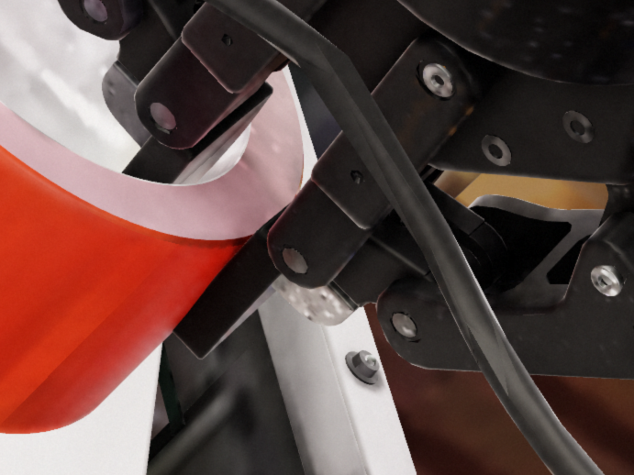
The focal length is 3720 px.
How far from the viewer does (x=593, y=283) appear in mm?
512

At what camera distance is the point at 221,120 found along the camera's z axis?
563 mm

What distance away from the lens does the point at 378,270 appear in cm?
54.8

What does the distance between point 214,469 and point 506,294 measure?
2.026 feet

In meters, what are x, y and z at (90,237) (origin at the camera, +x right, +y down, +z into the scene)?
(-0.033, 0.000, 0.545)

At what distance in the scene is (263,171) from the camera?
583mm

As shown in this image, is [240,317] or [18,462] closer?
[240,317]

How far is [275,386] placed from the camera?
1.133 meters

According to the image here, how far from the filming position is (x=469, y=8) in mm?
461

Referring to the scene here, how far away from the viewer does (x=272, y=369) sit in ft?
3.730

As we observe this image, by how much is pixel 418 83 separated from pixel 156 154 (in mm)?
70

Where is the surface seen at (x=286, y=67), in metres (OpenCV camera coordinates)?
(-0.010, -0.054, 1.186)

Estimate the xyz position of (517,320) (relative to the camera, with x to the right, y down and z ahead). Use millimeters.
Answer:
(28, 12, 527)

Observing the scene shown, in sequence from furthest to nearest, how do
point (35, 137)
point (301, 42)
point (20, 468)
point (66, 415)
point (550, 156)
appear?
1. point (20, 468)
2. point (66, 415)
3. point (35, 137)
4. point (550, 156)
5. point (301, 42)

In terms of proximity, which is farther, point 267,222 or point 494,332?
point 267,222

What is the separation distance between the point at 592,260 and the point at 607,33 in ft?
0.185

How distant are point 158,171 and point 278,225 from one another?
0.026 meters

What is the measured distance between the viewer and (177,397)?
1.170 metres

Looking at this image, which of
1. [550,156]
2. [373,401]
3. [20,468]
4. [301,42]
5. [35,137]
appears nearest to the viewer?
[301,42]

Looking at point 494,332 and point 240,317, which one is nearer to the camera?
point 494,332

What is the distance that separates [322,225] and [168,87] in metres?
0.031

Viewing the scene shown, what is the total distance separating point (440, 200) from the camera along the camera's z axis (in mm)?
552

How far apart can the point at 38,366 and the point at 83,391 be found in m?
0.016
